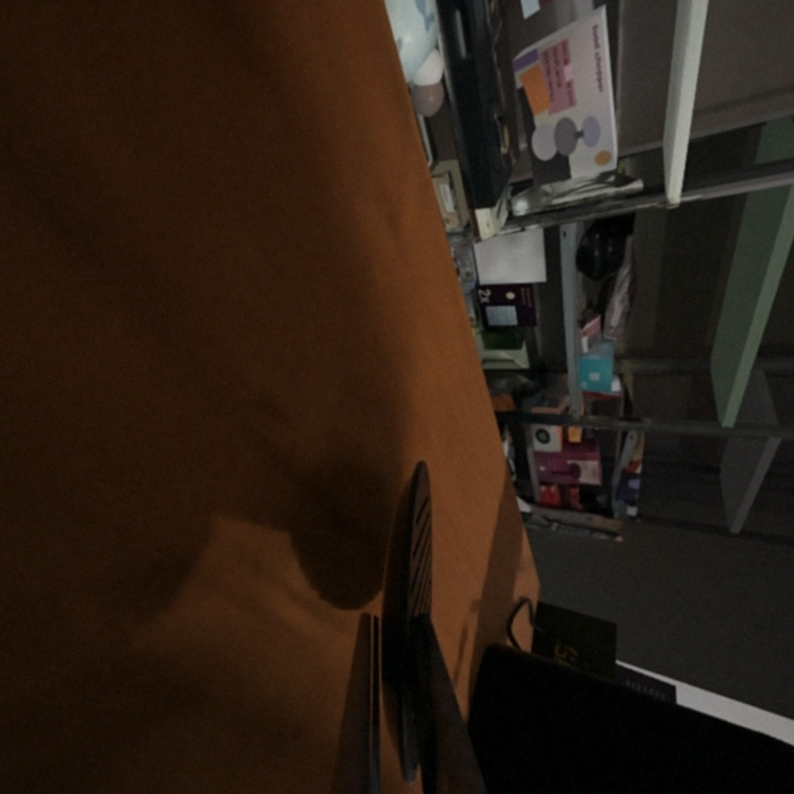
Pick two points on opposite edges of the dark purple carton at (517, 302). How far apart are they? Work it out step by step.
Physical size ~ 24.7 cm
Edge pixels: (477, 302), (542, 302)
Size in pixels = 542 - 477 = 65 px
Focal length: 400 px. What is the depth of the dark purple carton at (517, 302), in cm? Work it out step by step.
Depth = focal length * physical size / size in pixels = 400 * 24.7 / 65 = 152.0 cm
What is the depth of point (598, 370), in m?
1.537
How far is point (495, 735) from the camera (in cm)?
37.4
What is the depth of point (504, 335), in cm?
161.4
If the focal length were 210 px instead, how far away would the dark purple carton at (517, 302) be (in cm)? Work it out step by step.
Depth = focal length * physical size / size in pixels = 210 * 24.7 / 65 = 79.8 cm
